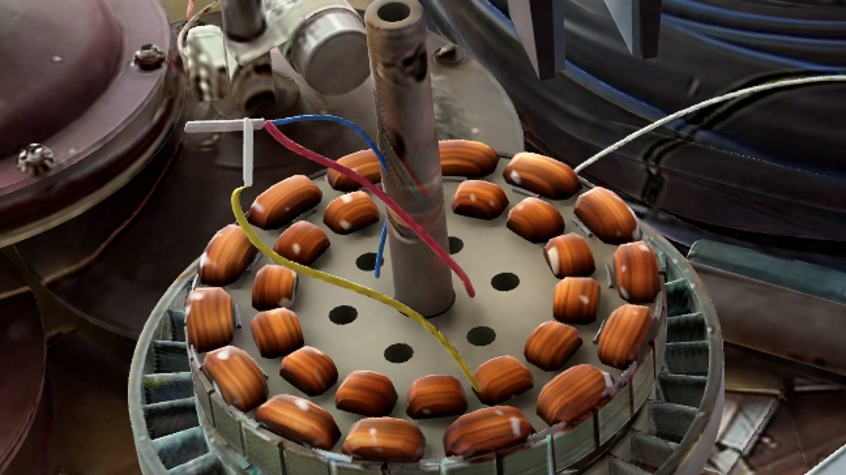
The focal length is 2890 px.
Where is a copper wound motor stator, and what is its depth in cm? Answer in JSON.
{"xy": [526, 371], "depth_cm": 70.7}
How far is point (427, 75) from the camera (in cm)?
69.1
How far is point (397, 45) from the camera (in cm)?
68.0
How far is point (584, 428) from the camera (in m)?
0.700
